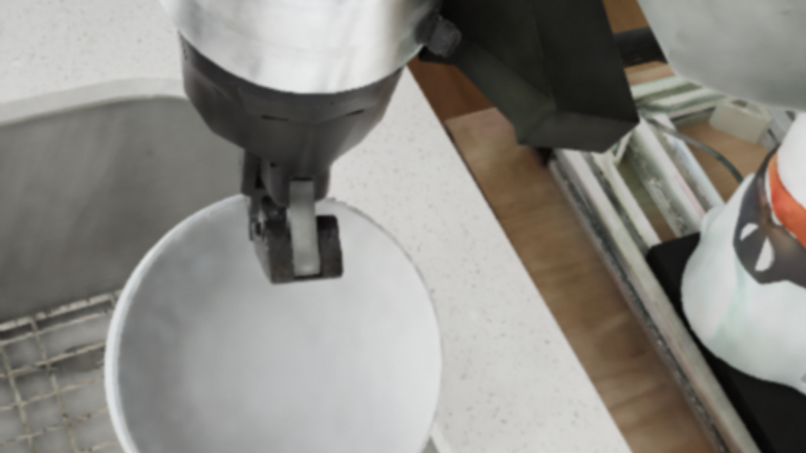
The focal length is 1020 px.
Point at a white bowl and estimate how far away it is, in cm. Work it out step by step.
Pixel: (200, 319)
Edges: (104, 369), (444, 369)
Size in pixels = 444 - 104 = 340 px
True size ≈ 15.7 cm
Distance from the camera = focal length · true size / size in pixels = 1020 · 15.7 / 340 = 47.1 cm
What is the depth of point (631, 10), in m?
2.188
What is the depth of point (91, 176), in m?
0.737
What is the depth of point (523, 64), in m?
0.313
